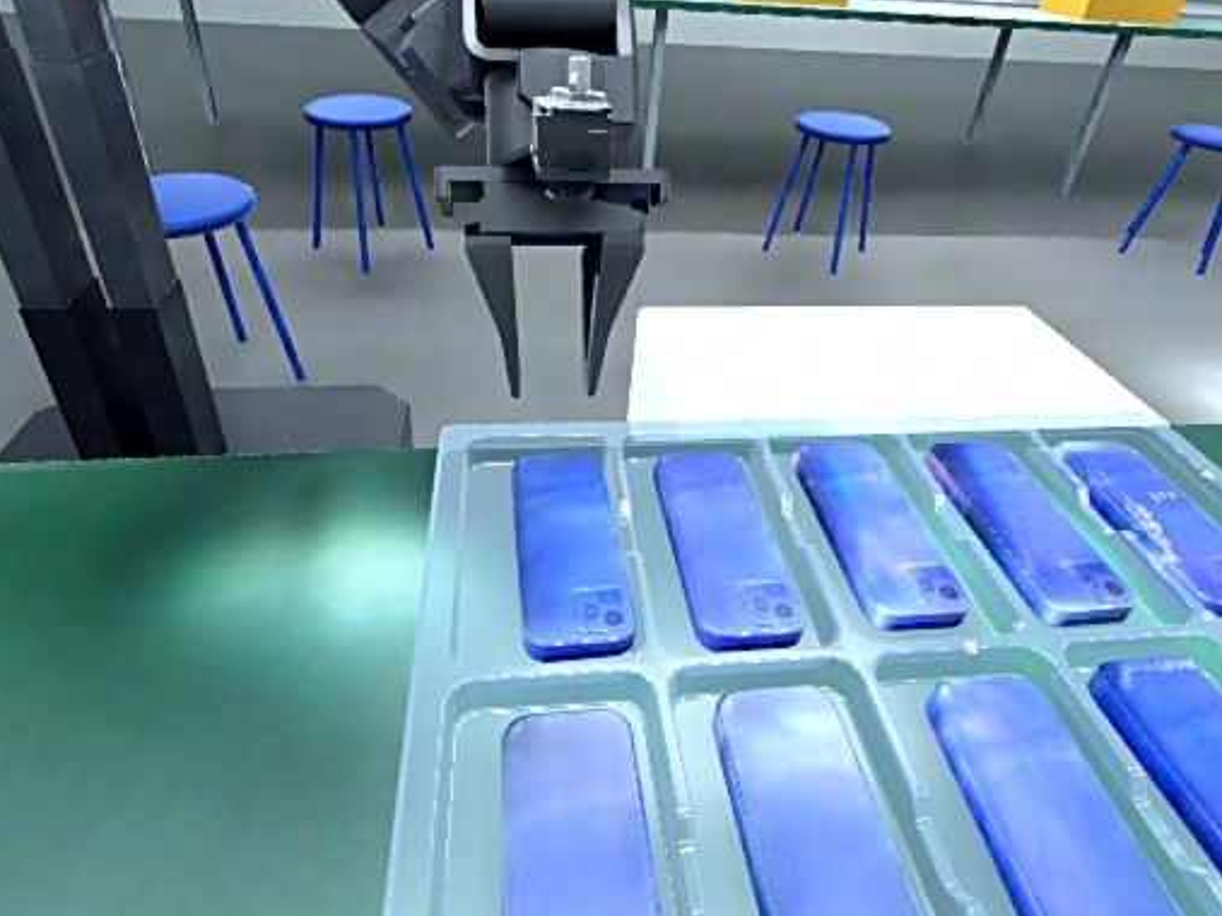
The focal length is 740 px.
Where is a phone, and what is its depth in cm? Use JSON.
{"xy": [586, 579], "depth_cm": 35.2}
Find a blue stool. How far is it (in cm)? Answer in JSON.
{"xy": [177, 191], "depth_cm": 150.9}
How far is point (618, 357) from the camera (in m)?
1.928
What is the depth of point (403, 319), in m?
2.022
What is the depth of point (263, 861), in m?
0.258
